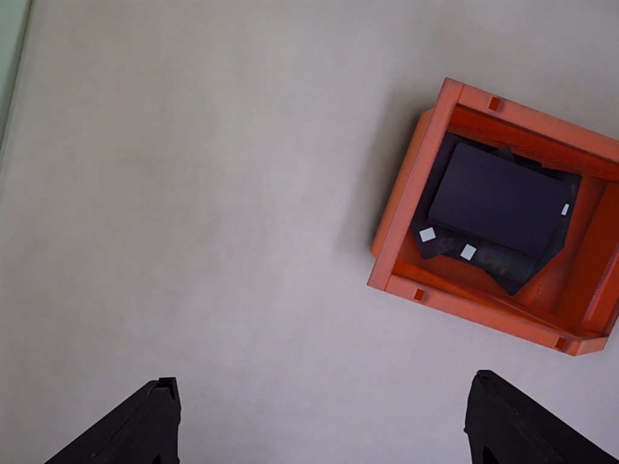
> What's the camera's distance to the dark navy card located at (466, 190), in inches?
Its depth is about 12.7 in.
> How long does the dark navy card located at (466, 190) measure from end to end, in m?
around 0.086 m
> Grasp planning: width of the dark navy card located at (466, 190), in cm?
Around 5.4 cm across.
